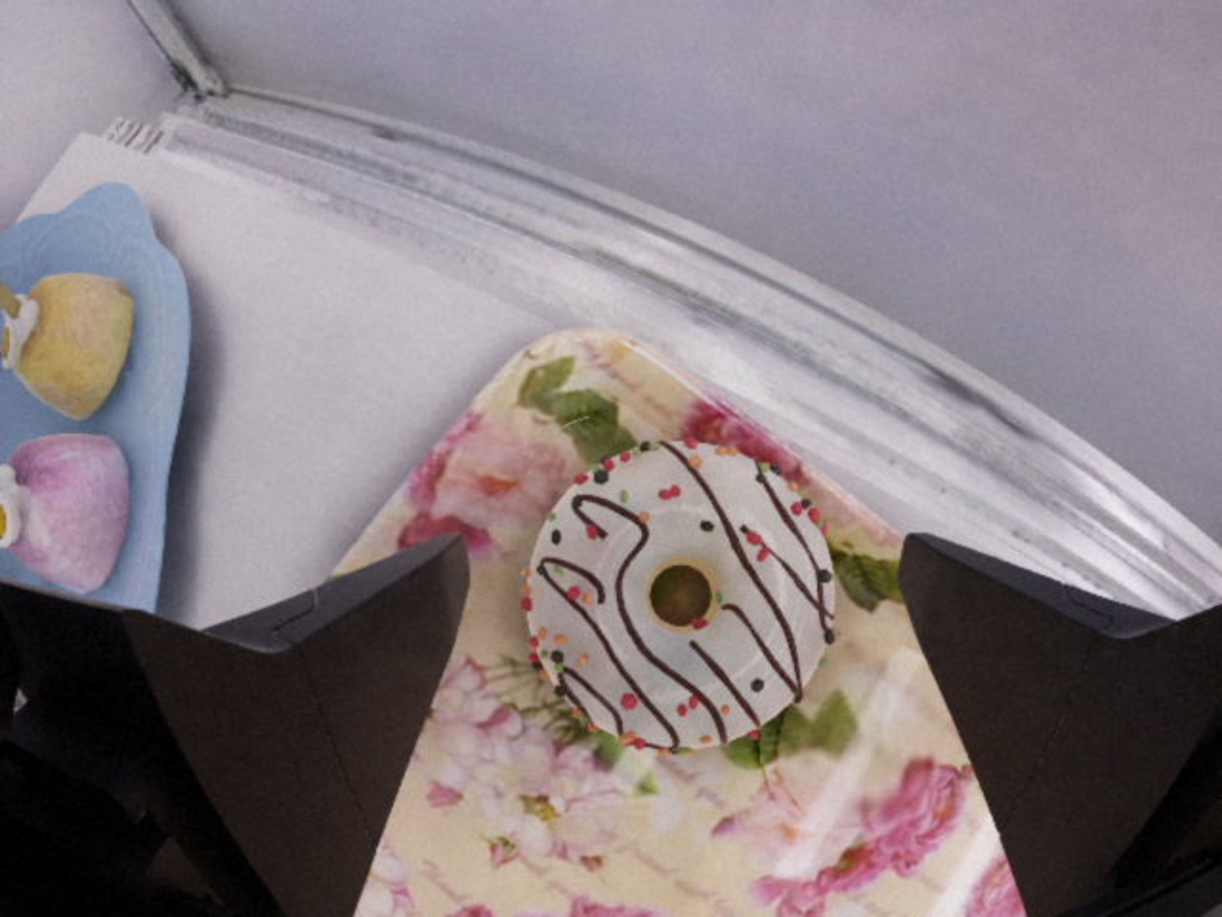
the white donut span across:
65 millimeters
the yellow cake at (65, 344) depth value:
141 millimeters
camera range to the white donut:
115 millimeters
